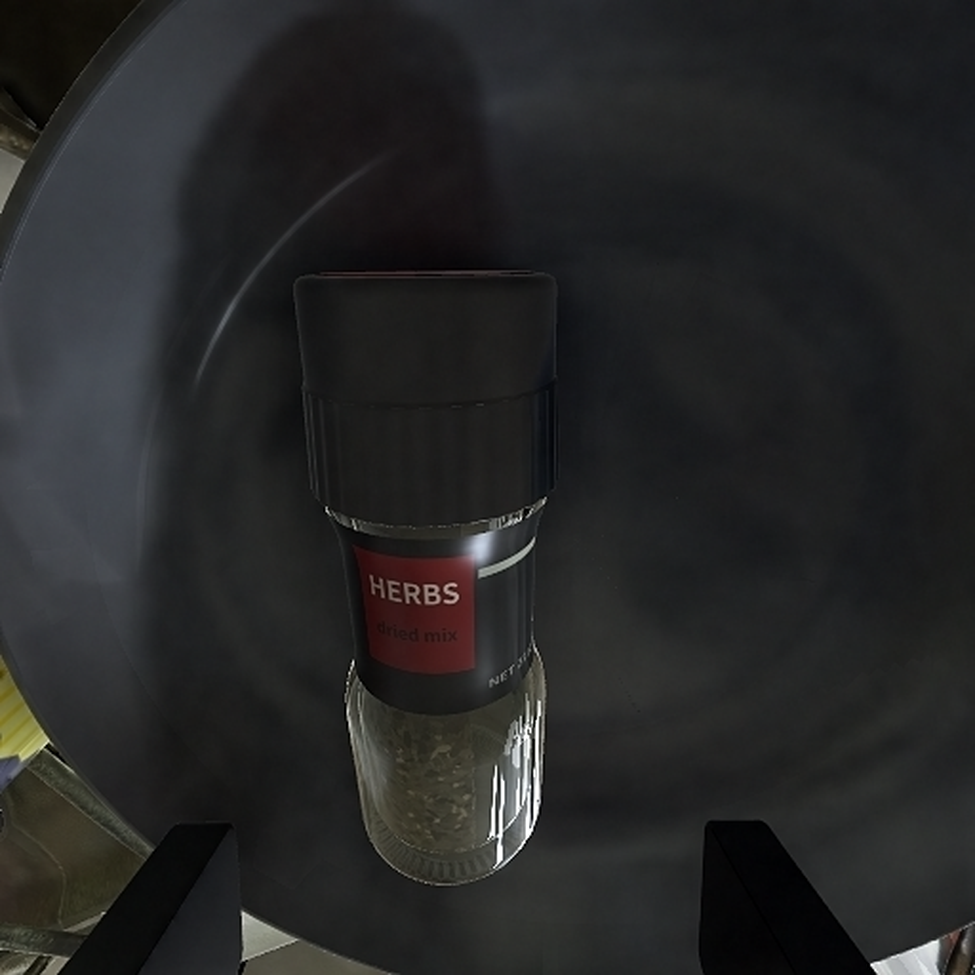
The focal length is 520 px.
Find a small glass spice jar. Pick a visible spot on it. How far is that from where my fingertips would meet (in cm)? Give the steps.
Where the fingertips would meet: pixel (471, 849), depth ≈ 7.3 cm
Small glass spice jar: pixel (438, 631), depth ≈ 8.7 cm
Forward = object depth - fingertip depth = 8.7 - 7.3 = 1.4 cm
Right of the fingertips ≈ -0.6 cm
Down from the fingertips ≈ -2.6 cm
Total distance = √(forward² + right² + down²) = √(1.4² + (-0.6)² + (-2.6)²) = 3.0 cm
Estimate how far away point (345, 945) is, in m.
0.122
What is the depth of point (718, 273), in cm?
10.1
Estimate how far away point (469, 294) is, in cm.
6.6
